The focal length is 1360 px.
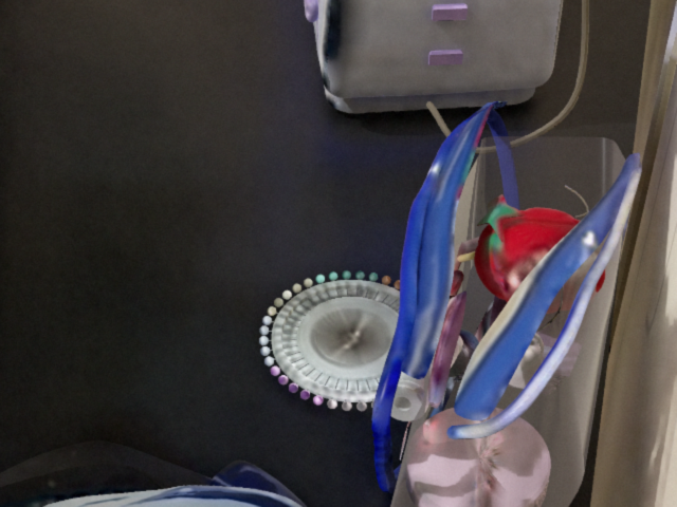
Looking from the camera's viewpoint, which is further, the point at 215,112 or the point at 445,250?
the point at 215,112

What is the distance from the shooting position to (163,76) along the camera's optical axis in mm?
707

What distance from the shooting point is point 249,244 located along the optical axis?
61.4cm

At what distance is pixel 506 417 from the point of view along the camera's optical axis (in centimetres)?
45.3

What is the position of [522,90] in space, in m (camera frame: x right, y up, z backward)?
(0.092, 0.082, -0.681)

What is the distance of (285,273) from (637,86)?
0.230 meters

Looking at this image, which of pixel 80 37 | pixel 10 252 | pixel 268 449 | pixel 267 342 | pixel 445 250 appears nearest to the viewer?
pixel 445 250

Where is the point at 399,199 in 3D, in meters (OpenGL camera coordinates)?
(0.029, 0.026, -0.639)

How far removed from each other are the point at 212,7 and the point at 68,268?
216mm

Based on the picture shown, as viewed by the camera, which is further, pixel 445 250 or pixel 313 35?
pixel 313 35

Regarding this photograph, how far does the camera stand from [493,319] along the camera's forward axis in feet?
1.718

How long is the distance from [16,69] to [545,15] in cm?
27.5

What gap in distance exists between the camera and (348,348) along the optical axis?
22.22 inches

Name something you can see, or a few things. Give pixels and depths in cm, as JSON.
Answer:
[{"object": "white round pin wheel", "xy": [317, 333], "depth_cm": 57.0}, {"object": "clear pouch", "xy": [508, 379], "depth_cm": 46.4}]

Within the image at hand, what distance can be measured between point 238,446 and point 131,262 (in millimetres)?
116

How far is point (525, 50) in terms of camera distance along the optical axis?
0.648m

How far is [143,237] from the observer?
0.616 m

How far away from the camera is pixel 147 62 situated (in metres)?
0.715
